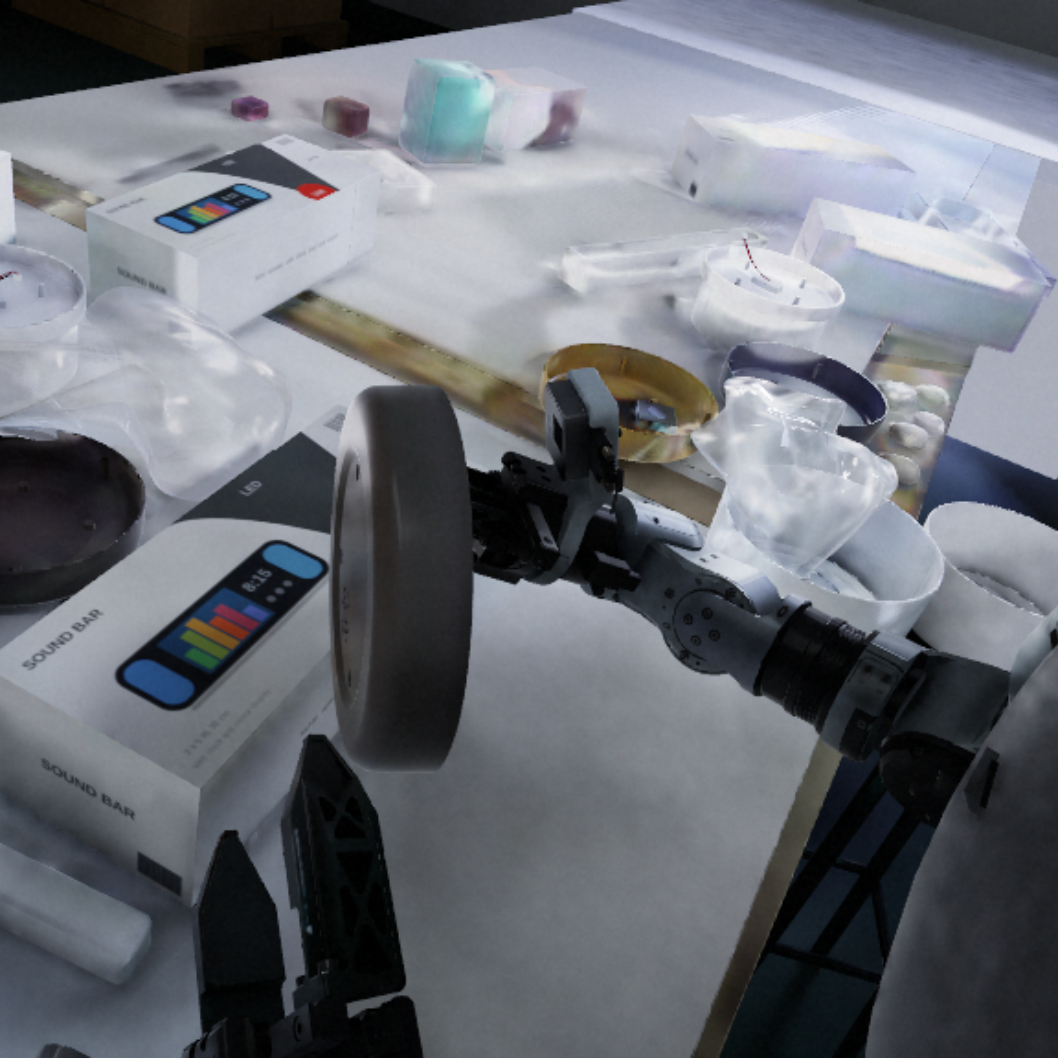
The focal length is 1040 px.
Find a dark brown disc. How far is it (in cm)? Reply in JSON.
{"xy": [405, 546], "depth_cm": 38.7}
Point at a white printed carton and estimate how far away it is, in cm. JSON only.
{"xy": [226, 247], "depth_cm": 97.5}
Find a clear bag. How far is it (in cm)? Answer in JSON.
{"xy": [201, 386], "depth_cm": 80.4}
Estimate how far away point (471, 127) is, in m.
1.535
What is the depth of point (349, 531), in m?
0.483
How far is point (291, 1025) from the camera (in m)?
0.265
